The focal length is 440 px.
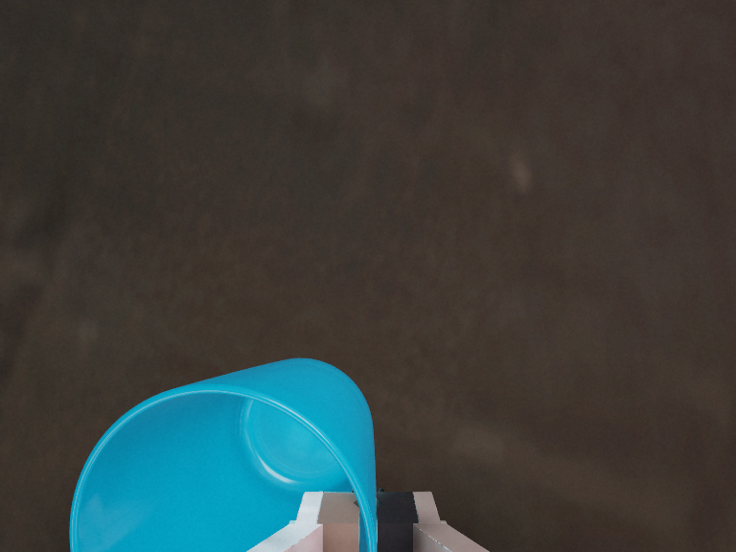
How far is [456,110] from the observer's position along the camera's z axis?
8.41 inches

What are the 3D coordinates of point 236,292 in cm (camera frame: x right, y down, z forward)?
(-6.8, 0.9, 22.6)

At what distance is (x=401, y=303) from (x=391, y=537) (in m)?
0.128

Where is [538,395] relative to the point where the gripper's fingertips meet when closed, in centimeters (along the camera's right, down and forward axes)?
(8.2, -0.7, 9.5)

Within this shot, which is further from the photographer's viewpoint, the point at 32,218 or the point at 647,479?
the point at 32,218

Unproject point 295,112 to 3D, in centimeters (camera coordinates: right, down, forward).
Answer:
(-3.7, -8.3, 22.1)

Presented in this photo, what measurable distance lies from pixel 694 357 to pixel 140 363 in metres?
0.274

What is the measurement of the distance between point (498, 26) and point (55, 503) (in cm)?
33.8

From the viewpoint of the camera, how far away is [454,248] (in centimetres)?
21.5

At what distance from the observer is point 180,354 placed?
0.229 metres

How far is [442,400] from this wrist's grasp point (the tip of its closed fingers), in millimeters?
106

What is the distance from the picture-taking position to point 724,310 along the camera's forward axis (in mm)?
203

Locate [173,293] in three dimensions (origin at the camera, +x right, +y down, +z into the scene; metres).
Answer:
(-0.101, 0.009, 0.229)

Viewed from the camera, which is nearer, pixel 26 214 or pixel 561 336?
pixel 561 336

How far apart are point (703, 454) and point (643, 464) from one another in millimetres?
27

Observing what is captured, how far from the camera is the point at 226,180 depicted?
225mm

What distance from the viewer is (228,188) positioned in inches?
8.87

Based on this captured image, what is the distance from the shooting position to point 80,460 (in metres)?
0.235

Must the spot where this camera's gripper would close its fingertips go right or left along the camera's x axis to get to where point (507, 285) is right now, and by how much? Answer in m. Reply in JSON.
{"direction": "right", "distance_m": 0.068}

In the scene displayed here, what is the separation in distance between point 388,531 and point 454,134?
0.575 ft

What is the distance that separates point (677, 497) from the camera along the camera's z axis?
206mm

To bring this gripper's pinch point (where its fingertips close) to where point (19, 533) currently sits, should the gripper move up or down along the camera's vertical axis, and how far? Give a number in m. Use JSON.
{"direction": "down", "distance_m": 0.076}

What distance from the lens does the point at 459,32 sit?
0.213 m

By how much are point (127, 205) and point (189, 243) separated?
39 millimetres

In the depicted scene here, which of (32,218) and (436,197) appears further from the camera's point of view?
(32,218)
